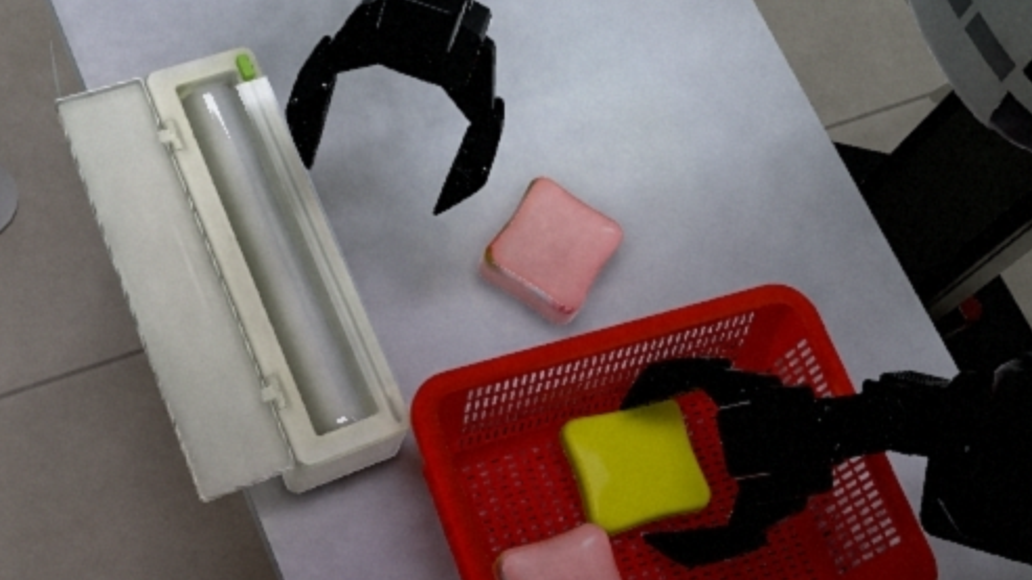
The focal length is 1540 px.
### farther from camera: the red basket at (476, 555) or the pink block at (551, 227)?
The pink block sits farther back.

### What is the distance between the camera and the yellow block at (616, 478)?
46.2 inches or so.

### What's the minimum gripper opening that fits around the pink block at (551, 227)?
Just about 3.3 inches.

